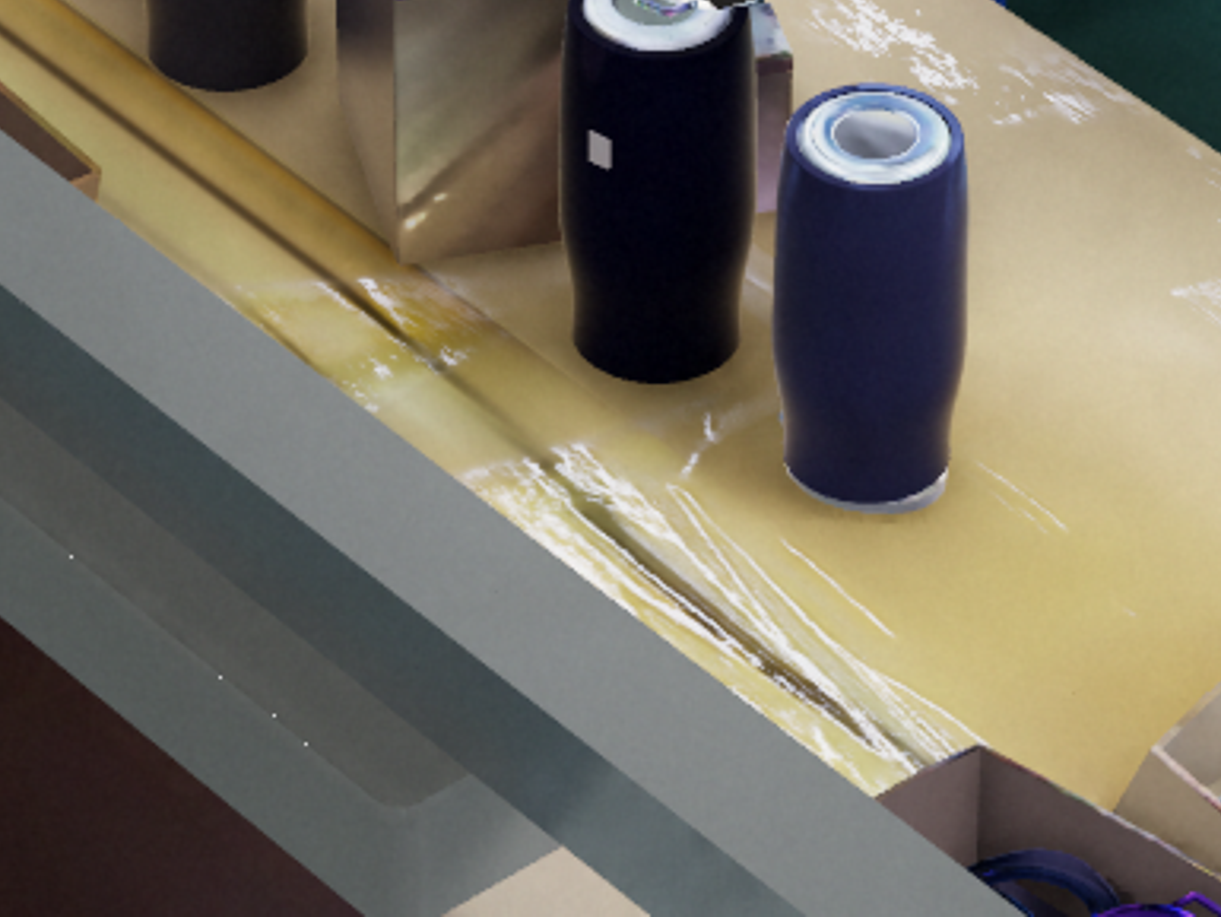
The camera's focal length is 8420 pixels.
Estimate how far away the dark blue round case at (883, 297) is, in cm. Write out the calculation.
True size ≈ 7.8 cm
Opposite edges: (774, 295), (966, 300)
Apparent size = √((966 − 774)² + (300 − 295)²) = 192 px
Distance = focal length × true size / apparent size = 8420 × 7.8 / 192 = 342.1 cm
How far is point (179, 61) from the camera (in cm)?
366.7
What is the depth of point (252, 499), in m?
2.138
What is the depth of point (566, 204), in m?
3.481
